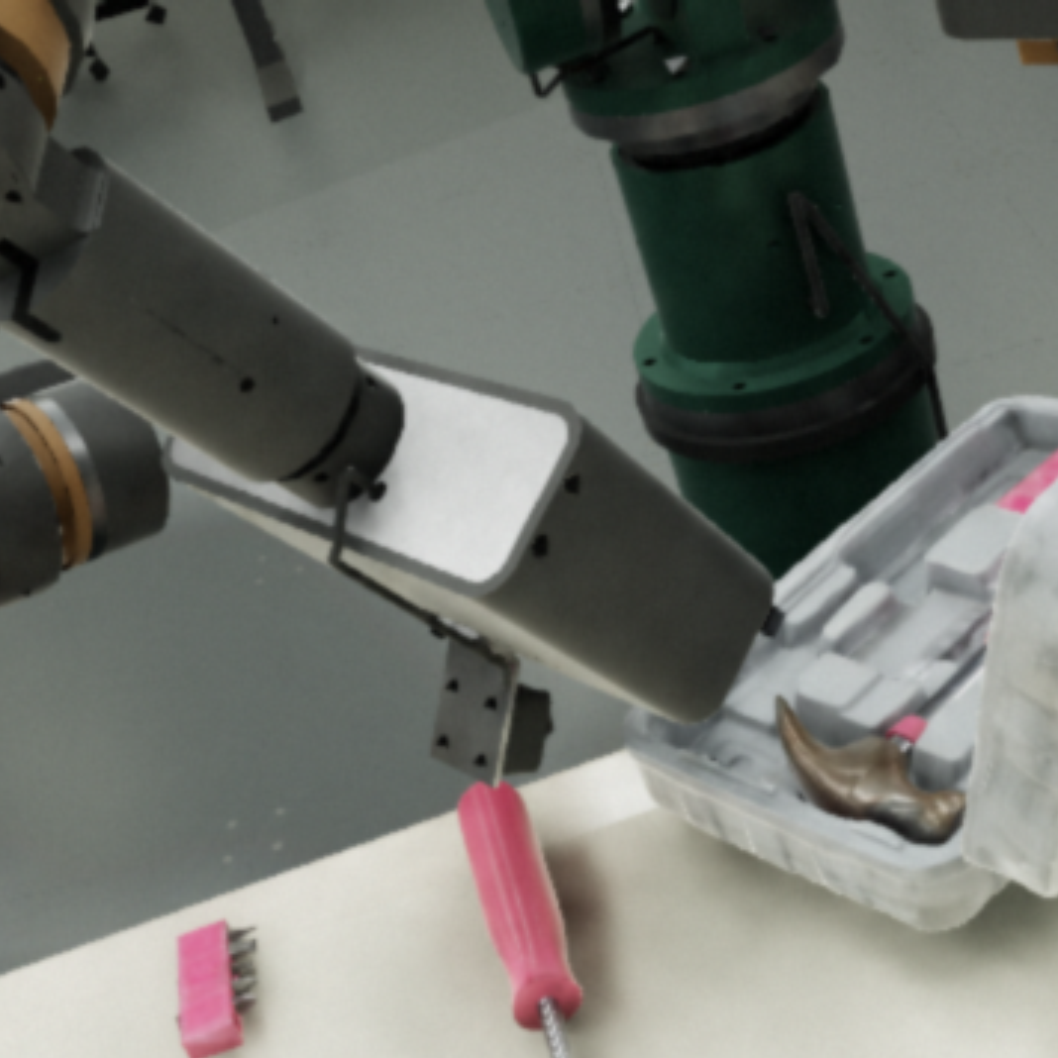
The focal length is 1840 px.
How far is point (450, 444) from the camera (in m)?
0.423
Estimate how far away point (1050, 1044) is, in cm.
44.3
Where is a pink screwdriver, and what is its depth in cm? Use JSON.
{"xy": [542, 976], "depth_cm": 49.0}
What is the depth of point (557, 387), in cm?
240.0
